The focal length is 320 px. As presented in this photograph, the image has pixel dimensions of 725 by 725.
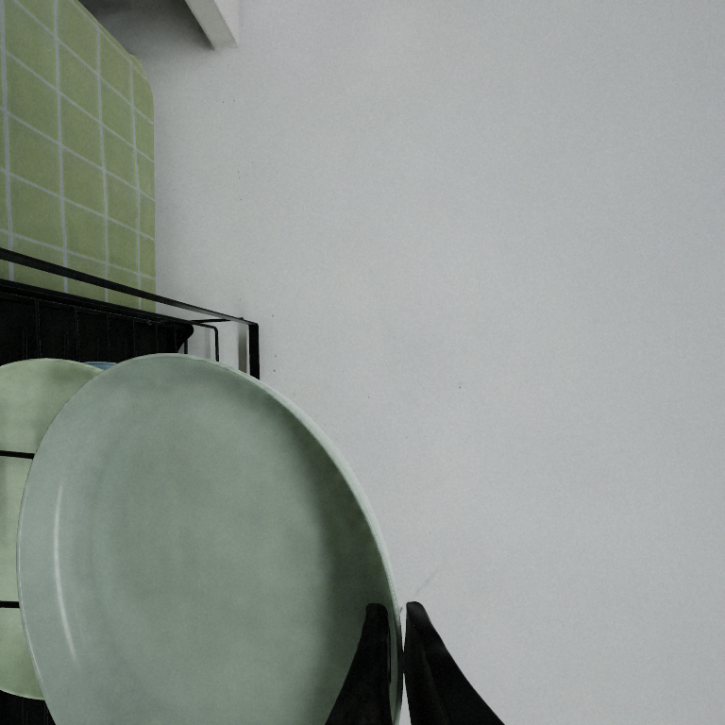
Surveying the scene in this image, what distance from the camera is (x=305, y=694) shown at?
0.406ft

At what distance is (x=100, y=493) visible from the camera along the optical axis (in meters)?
0.162

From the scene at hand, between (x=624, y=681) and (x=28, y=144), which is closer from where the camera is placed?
(x=28, y=144)

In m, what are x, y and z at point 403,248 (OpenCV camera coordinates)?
(0.050, -0.138, 0.390)

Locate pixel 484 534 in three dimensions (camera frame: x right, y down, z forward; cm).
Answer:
(14.2, 20.0, 37.5)

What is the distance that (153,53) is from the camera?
0.444 metres

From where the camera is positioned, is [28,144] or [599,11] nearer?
[28,144]

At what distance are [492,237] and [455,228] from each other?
43 millimetres

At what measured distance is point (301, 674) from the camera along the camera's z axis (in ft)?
0.408

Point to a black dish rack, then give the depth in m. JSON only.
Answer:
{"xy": [29, 261], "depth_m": 0.152}

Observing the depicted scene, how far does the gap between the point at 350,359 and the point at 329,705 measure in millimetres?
309

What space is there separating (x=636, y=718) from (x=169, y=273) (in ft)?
2.499

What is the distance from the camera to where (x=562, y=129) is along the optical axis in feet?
1.191

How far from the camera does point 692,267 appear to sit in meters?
0.343

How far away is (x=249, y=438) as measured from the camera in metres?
0.134

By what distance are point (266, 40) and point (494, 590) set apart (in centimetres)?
73.7

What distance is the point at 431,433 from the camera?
38.4 cm

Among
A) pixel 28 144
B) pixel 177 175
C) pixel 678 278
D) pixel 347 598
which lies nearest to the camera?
pixel 347 598
